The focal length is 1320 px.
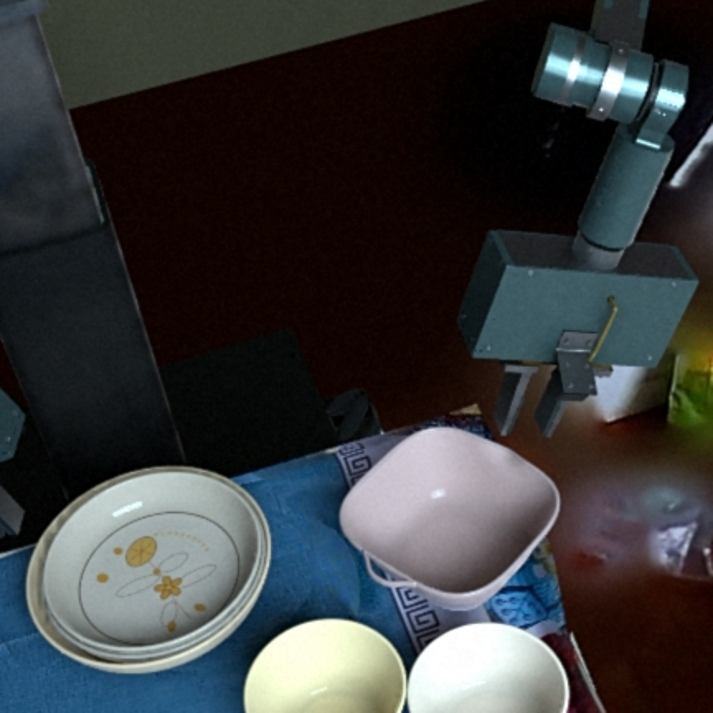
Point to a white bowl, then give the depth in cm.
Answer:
[456,694], 100.3 cm

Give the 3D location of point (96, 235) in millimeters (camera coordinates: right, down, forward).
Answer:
(-252, -118, 1277)

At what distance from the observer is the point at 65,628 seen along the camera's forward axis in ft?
3.425

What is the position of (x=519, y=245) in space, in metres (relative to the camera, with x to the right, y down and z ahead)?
(0.114, -0.078, 0.930)

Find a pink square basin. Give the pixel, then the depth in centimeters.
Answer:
(474, 505), 113.5 centimeters

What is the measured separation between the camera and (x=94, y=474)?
1480 mm

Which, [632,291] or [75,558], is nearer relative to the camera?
[632,291]

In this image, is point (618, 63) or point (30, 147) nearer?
point (618, 63)

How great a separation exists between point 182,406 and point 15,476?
246mm

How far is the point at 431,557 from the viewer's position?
3.627ft

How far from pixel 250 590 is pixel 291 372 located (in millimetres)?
848

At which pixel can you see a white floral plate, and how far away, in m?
(101,573), 1.117 m

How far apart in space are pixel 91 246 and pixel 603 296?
21.86 inches

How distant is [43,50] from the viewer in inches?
45.45

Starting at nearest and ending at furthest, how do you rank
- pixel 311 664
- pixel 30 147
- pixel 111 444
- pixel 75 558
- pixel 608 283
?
pixel 608 283, pixel 311 664, pixel 75 558, pixel 30 147, pixel 111 444

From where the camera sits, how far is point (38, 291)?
1299mm

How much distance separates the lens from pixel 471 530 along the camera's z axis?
3.676ft

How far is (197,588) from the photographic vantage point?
1094 millimetres

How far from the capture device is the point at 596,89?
2.787 ft

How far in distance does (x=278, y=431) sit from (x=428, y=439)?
70.1 cm
